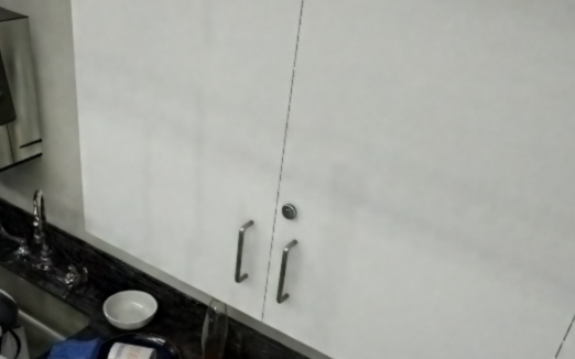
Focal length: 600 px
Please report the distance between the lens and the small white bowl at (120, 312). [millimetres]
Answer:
1637 mm.
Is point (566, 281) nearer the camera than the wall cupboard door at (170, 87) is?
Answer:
Yes.
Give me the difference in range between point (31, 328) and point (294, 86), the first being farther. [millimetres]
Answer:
944 mm.
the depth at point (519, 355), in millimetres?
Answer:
749 mm.
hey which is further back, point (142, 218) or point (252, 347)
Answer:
Point (252, 347).
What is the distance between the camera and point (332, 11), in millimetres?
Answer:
747 mm.
